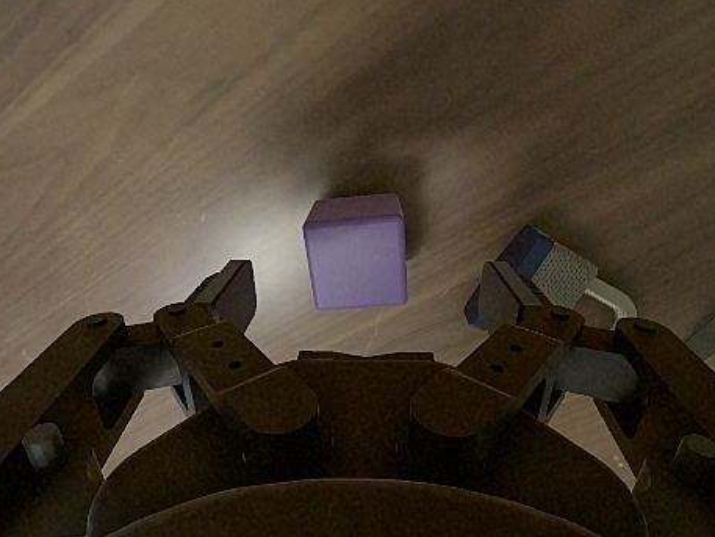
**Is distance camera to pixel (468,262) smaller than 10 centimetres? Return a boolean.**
False

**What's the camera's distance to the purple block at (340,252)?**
16.6 centimetres

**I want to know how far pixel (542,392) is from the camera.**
8.5 centimetres

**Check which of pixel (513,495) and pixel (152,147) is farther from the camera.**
Pixel (152,147)

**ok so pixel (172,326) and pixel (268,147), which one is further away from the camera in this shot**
Pixel (268,147)

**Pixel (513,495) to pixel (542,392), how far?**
3.4 centimetres

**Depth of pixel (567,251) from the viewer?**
18.6 centimetres

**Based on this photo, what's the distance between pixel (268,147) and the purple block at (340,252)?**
6.6 centimetres

